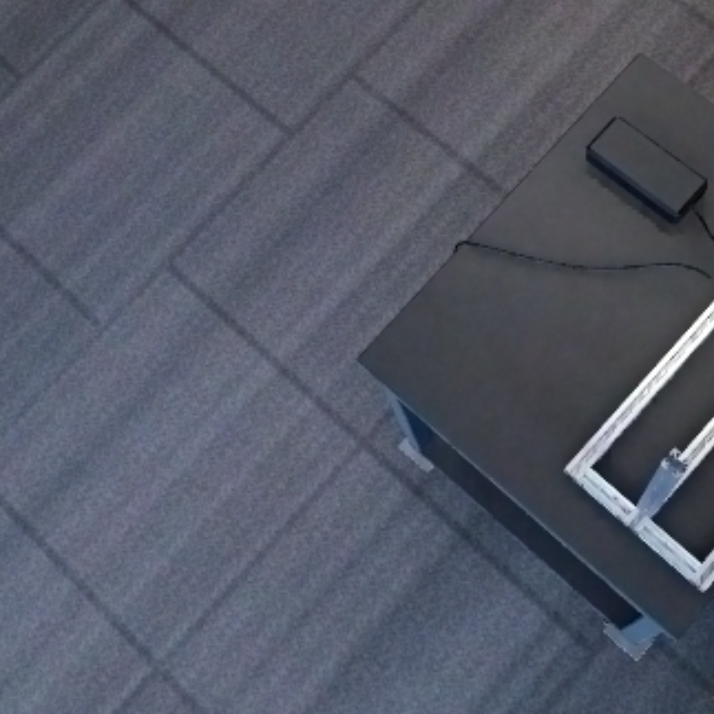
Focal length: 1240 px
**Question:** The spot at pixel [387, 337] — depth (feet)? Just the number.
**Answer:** 4.9

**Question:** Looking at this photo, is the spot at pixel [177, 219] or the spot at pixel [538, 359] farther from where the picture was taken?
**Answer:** spot at pixel [177, 219]

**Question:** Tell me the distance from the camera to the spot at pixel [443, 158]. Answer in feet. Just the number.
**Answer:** 7.4

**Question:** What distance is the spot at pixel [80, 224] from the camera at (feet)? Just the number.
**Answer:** 7.6

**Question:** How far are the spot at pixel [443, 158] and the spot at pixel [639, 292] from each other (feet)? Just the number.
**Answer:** 2.8

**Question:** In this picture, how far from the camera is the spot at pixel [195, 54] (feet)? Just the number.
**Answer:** 7.8

